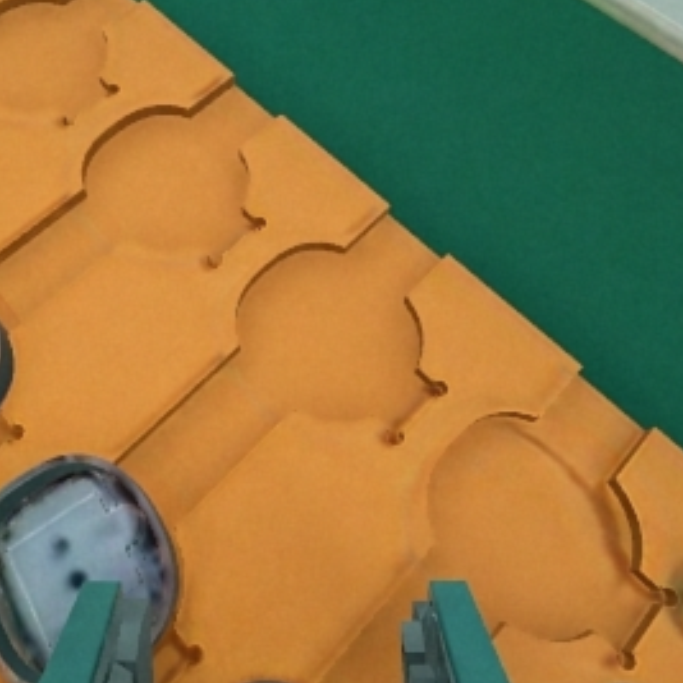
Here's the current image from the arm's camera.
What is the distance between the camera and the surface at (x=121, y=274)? roughly 116 millimeters
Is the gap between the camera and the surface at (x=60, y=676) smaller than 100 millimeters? yes
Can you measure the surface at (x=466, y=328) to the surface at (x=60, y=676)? roughly 74 millimeters
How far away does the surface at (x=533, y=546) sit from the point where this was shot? roughly 113 millimeters
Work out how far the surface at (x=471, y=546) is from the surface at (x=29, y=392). roughly 69 millimeters
